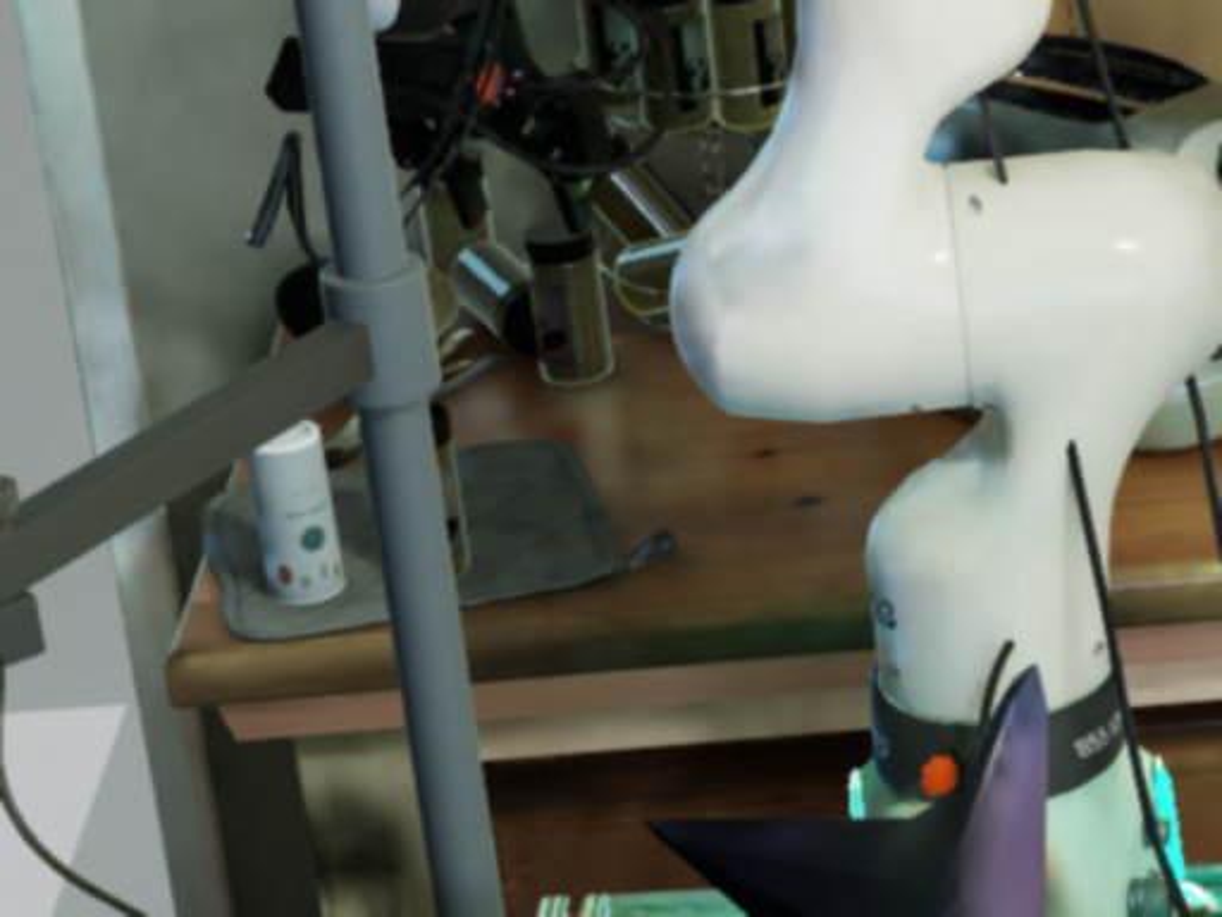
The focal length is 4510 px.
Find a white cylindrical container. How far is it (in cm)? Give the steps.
Pixel: (304, 490)
Edge pixels: (258, 520), (331, 508)
Size in pixels = √((331 − 258)² + (520 − 508)²) = 74 px
Actual size ≈ 4.0 cm
Distance from the camera = focal length × actual size ÷ size in pixels = 4510 × 4.0 ÷ 74 = 243.8 cm
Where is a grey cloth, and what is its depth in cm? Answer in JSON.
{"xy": [514, 521], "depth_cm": 248.7}
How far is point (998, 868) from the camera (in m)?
1.936
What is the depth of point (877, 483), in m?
2.486
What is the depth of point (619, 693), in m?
2.400
